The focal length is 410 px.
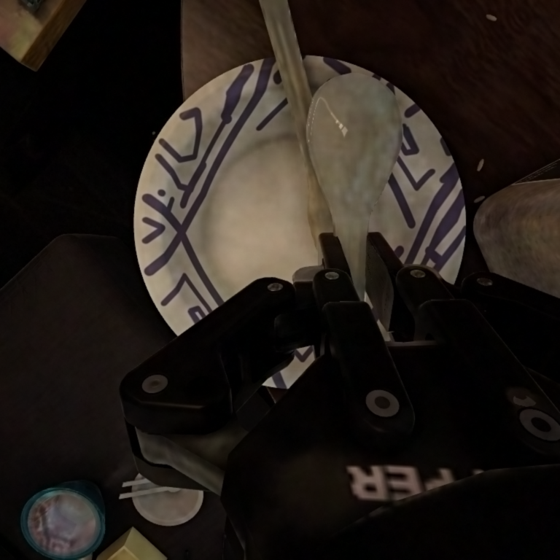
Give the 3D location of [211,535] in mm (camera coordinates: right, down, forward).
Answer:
(-175, 647, 1026)

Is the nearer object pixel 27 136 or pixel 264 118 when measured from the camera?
pixel 264 118

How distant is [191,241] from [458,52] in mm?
164

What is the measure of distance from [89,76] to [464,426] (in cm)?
142.7

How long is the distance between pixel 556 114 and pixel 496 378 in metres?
0.196

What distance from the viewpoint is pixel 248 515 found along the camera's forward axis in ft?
0.207

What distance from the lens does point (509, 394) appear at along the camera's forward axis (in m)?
0.074

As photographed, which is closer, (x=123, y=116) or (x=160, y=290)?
(x=160, y=290)

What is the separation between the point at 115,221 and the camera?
4.178 ft

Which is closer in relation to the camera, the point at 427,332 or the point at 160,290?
the point at 427,332

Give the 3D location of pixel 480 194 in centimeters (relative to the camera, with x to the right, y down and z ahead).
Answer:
(10.6, -4.5, 21.5)

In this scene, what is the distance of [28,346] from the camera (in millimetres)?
941

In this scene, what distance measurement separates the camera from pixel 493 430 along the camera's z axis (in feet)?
0.236

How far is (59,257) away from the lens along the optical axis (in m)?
0.909

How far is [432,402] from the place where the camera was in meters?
0.081

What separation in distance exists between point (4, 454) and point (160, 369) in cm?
117.3

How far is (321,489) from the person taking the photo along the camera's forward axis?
0.214 feet
